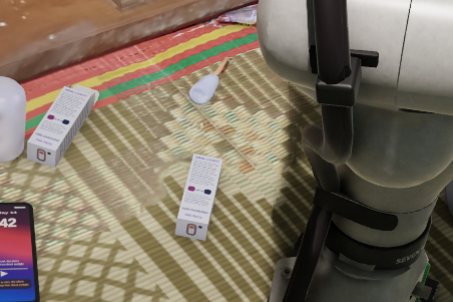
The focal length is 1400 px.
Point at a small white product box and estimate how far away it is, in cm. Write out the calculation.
Pixel: (207, 171)
Endpoints: (183, 193), (214, 200)
Size in pixels = sqrt((214 - 183)^2 + (200 - 193)^2) = 32 px
Physical size ≈ 3.7 cm
Depth = focal length * physical size / size in pixels = 1400 * 3.7 / 32 = 161.9 cm
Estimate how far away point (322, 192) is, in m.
1.424
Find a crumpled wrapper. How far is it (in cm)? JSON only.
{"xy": [243, 18], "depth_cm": 189.9}
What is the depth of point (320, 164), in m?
1.358
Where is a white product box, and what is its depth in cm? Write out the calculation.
Pixel: (70, 117)
Endpoints: (45, 114), (76, 133)
Size in pixels = sqrt((76 - 45)^2 + (133 - 114)^2) = 36 px
Physical size ≈ 4.4 cm
Depth = focal length * physical size / size in pixels = 1400 * 4.4 / 36 = 171.1 cm
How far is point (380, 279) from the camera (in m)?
1.465
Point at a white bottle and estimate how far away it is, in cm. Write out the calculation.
Pixel: (4, 95)
Endpoints: (1, 76), (1, 162)
Size in pixels = 162 - 76 = 86 px
Physical size ≈ 10.4 cm
Depth = focal length * physical size / size in pixels = 1400 * 10.4 / 86 = 169.3 cm
